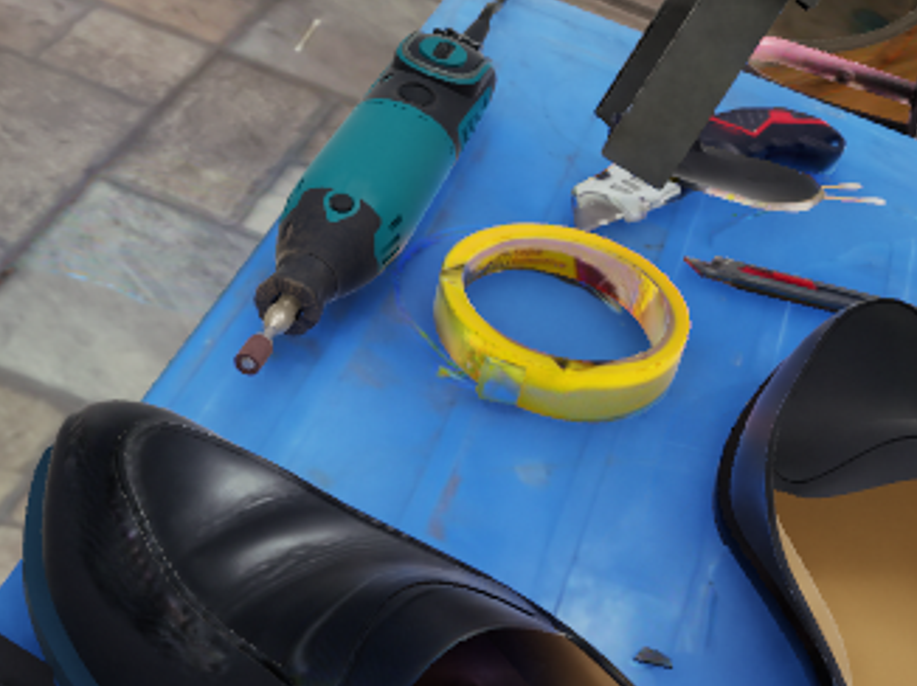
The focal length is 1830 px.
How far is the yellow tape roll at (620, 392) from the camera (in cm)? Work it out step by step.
Real size ~ 9.8 cm
Edge pixels: (436, 288), (680, 355)
Size in pixels = sqrt((680 - 436)**2 + (355 - 288)**2) = 253 px
Distance = focal length * real size / size in pixels = 1830 * 9.8 / 253 = 70.9 cm
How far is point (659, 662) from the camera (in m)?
0.613
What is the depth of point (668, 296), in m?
0.744
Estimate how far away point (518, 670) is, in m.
0.569
